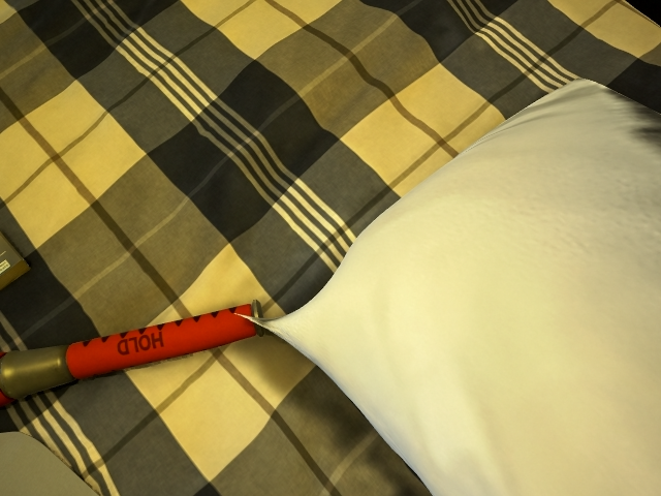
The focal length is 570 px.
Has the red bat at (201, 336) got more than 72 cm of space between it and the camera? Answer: nope
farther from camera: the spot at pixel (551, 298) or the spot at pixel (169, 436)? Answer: Of the pair the spot at pixel (551, 298) and the spot at pixel (169, 436), the one farther out is the spot at pixel (169, 436).
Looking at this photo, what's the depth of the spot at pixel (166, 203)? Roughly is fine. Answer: From the viewpoint of this photo, the spot at pixel (166, 203) is 60 cm away.
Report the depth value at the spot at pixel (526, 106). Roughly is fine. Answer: The picture puts the spot at pixel (526, 106) at a depth of 62 cm.
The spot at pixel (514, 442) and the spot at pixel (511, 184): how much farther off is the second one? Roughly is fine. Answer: The additional distance from the camera to the spot at pixel (511, 184), beyond the spot at pixel (514, 442), is 8 cm.
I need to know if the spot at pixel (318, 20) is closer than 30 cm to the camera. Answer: nope
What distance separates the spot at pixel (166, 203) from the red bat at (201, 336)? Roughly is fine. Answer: The actual distance between the spot at pixel (166, 203) and the red bat at (201, 336) is close to 16 cm.
